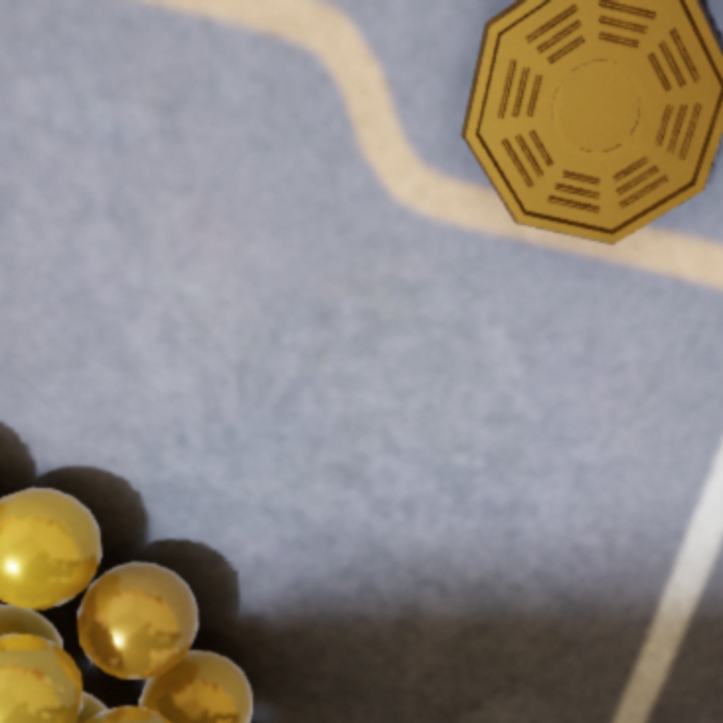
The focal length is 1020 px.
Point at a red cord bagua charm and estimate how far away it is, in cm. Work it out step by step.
Position in the image: (613, 135)
Edges: (472, 83), (720, 137)
Span in the image = √((720 − 472)² + (137 − 83)²) = 254 px
Real span ≈ 2.0 cm
Distance = focal length × real span / span in the image = 1020 × 2.0 / 254 = 8.0 cm
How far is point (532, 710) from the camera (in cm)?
11.2
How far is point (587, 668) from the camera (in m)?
0.110
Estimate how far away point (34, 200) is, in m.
0.086
